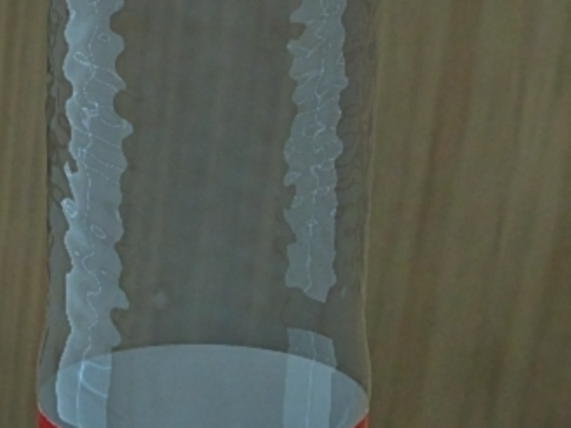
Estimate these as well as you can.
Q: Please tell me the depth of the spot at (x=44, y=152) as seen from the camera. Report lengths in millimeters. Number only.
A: 279
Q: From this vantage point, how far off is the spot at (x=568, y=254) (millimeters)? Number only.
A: 232
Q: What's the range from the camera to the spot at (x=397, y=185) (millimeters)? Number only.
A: 244
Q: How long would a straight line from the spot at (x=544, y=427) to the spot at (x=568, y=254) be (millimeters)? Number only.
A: 47
